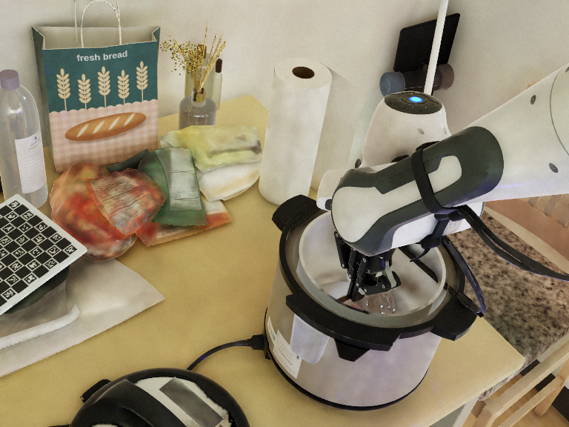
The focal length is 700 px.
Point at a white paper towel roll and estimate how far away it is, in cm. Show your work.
Location: (315, 120)
Endpoints: (266, 128), (353, 139)
Span in pixels = √((353 − 266)² + (139 − 128)²) = 88 px
Physical span ≈ 16.4 cm
Depth = focal length × physical span / span in pixels = 700 × 16.4 / 88 = 130.5 cm
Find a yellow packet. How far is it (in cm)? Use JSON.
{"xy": [234, 142], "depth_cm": 144.8}
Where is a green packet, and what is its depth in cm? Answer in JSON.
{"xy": [178, 213], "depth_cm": 132.4}
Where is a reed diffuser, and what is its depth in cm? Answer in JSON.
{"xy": [193, 113], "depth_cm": 146.2}
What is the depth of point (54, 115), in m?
1.30
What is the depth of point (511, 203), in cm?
184.7
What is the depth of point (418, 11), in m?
1.88
